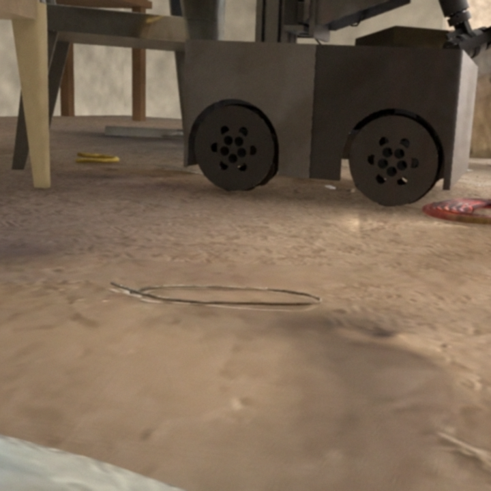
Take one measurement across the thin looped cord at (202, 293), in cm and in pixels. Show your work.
True span ≈ 20.0 cm
Edge pixels: (129, 291), (320, 298)
Span in pixels = √((320 − 129)² + (298 − 291)²) = 191 px
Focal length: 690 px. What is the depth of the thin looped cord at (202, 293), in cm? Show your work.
Depth = focal length × true span / span in pixels = 690 × 20.0 / 191 = 72.3 cm
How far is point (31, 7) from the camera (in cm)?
132.9
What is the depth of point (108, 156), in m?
2.098
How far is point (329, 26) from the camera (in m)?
1.674
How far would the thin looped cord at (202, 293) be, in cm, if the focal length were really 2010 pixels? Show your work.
Depth = focal length × true span / span in pixels = 2010 × 20.0 / 191 = 210.5 cm
